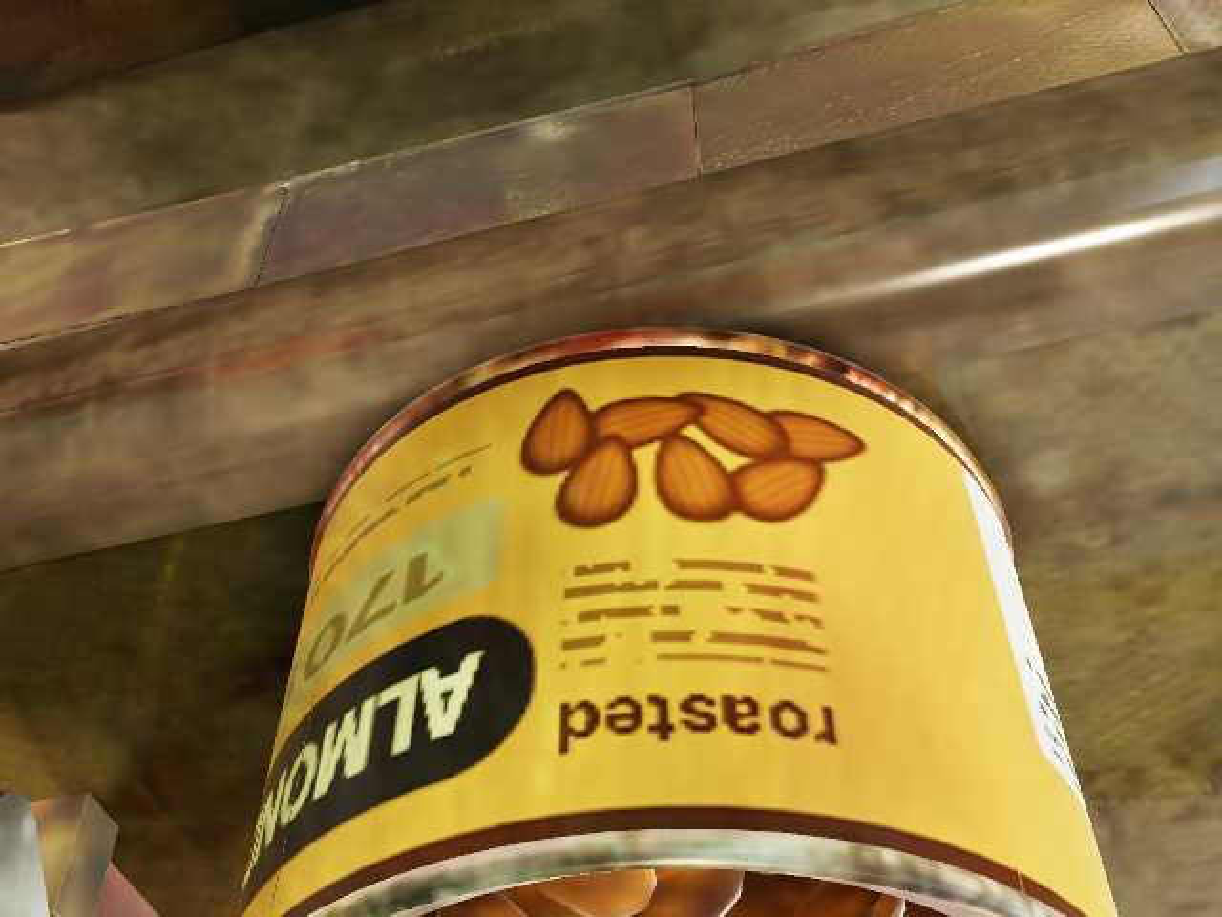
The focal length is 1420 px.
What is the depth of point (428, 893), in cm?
10.1
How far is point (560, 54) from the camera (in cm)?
31.1
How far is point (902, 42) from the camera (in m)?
0.30
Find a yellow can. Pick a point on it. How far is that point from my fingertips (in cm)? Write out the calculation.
Where the fingertips would meet: pixel (679, 809), depth ≈ 10.7 cm
Yellow can: pixel (678, 579), depth ≈ 11.8 cm
Ahead = object depth − fingertip depth = 11.8 − 10.7 = 1.1 cm
Right of the fingertips ≈ 0.0 cm
Down from the fingertips ≈ -1.6 cm
Straight-line distance = √(ahead² + right² + down²) = √(1.1² + 0.0² + (-1.6)²) = 1.9 cm
